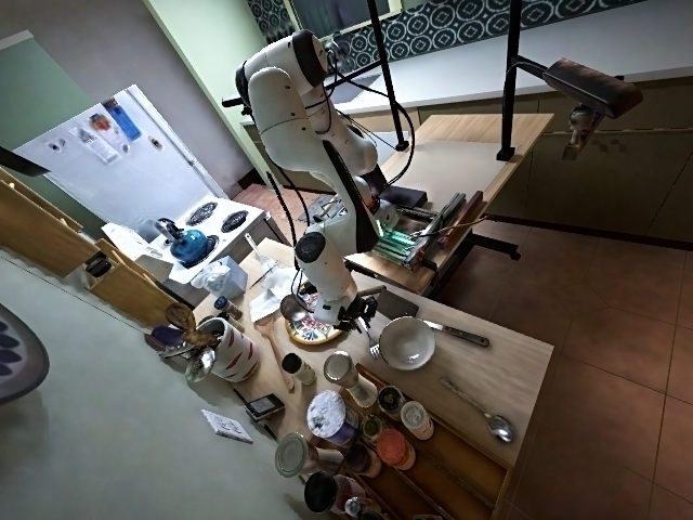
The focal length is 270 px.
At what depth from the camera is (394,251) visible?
100.0 cm

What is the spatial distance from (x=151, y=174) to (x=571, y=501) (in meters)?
2.747

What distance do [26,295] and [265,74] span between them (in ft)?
1.842

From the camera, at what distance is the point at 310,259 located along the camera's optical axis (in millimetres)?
520

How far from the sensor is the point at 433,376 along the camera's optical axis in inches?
25.88

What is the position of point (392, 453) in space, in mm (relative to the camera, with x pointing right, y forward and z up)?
(83, 486, -350)

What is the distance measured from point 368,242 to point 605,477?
140.7cm

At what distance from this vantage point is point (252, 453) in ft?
1.740

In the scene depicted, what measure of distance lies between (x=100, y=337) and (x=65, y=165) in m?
1.619

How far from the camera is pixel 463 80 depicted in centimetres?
161.8

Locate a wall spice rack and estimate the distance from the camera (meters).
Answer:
(25, 221), 0.575 meters

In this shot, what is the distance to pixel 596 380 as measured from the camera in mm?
1257

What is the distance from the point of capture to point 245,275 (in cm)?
117.4

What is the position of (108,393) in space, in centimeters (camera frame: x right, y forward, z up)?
(-32.6, 36.8, -18.3)

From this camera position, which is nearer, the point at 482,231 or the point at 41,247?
the point at 41,247

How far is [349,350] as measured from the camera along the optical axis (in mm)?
784

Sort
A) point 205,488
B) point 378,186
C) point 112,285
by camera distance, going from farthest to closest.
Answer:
point 378,186 > point 112,285 > point 205,488

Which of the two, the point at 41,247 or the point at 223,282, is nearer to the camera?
the point at 41,247
